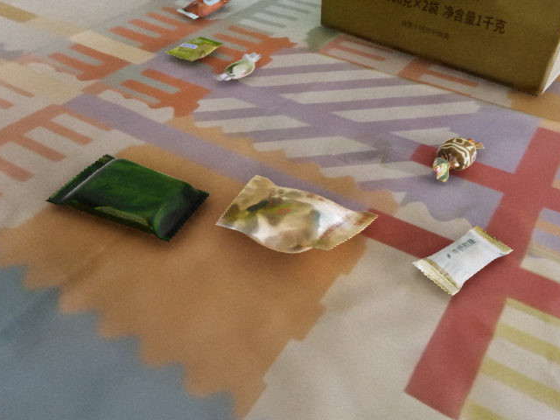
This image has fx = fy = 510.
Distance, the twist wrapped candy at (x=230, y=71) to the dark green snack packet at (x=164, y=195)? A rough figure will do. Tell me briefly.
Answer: approx 17 centimeters
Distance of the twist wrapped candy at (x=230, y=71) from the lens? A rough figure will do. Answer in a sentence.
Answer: The depth is 44 centimeters.
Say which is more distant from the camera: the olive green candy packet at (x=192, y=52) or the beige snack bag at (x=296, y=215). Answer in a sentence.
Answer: The olive green candy packet is farther.
